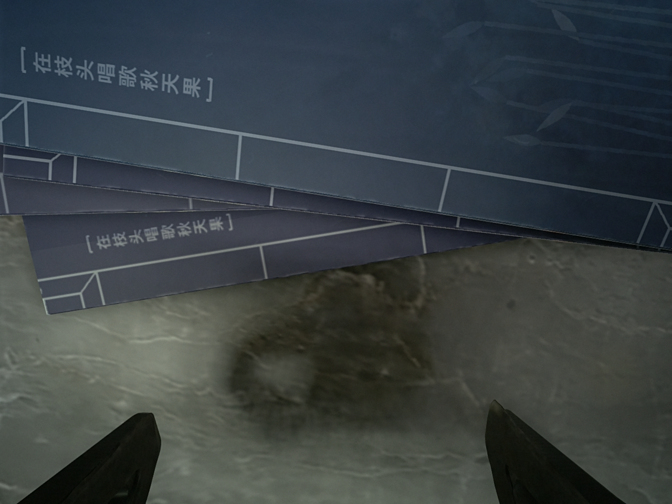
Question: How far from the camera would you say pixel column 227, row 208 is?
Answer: 10.0 centimeters

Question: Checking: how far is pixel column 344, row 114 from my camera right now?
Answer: 8.1 centimeters

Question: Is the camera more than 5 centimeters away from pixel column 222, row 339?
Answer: yes

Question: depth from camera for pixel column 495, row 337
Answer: 12.0 centimeters

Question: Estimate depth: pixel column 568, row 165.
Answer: 8.3 centimeters

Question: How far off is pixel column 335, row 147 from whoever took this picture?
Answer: 8.3 centimeters

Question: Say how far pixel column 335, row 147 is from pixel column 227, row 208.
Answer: 3.6 centimeters

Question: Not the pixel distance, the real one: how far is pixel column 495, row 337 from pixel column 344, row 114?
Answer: 8.8 centimeters

